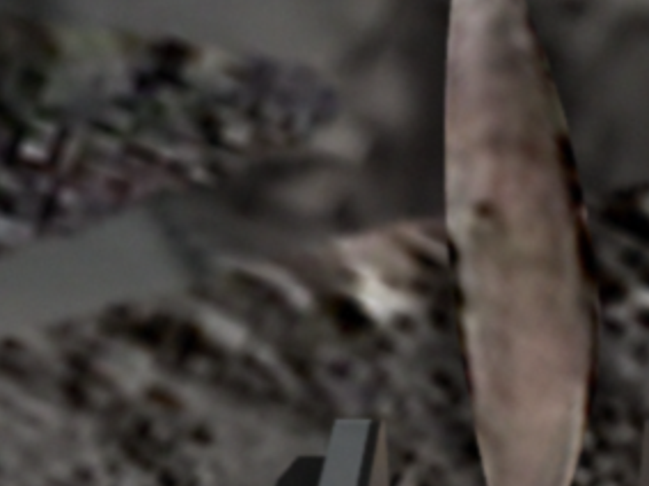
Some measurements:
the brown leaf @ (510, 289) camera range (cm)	18.2
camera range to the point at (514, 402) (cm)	19.1
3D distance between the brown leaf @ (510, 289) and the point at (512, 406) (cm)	2.5
